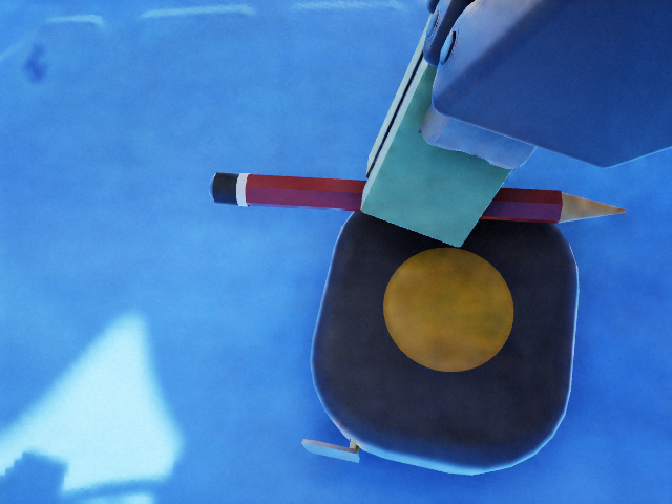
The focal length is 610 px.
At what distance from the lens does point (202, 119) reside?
20.4 centimetres

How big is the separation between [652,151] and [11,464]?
6.52 inches

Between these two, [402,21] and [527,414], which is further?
[402,21]

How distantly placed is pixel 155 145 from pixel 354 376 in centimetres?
10.9

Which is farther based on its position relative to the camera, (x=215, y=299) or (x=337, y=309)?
(x=215, y=299)

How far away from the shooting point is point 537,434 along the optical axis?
13.1 centimetres

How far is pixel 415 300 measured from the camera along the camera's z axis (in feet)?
0.461

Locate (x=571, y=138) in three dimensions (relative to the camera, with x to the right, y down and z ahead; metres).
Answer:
(0.029, -0.014, 0.077)

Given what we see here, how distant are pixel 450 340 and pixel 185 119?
0.393 feet

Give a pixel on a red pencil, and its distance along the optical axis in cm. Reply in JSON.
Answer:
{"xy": [340, 200], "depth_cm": 13.6}

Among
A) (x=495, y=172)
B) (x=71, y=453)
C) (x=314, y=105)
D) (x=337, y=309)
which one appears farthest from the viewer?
(x=314, y=105)

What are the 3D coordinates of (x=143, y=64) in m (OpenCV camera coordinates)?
(-0.067, -0.065, 0.213)

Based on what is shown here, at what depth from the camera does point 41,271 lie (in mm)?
183

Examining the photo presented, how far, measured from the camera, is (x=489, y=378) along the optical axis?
134mm

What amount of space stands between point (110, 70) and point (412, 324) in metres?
0.144

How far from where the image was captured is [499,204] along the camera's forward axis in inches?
5.19

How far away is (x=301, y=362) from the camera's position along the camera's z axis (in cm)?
17.4

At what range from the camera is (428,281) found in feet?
0.466
